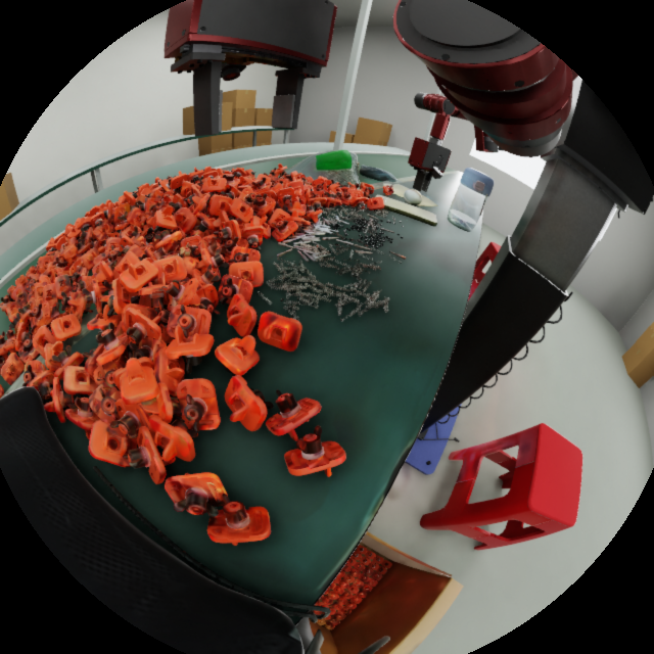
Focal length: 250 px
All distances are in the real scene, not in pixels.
- line length the point at column 156, row 193 to the point at column 458, row 257: 52.7 cm
- the point at column 110, row 252 depth from viewpoint: 20.5 cm
- straight-line distance the point at column 111, row 407 to the point at column 94, row 234: 33.0 cm
- dist the point at column 50, row 336 to the point at column 110, row 252: 12.4 cm
- the point at column 458, row 257 depth estimate: 38.2 cm
- distant one of the point at column 477, row 548, the point at column 156, row 193: the point at column 477, row 548
- camera-to-point at column 94, row 234 distance: 24.7 cm
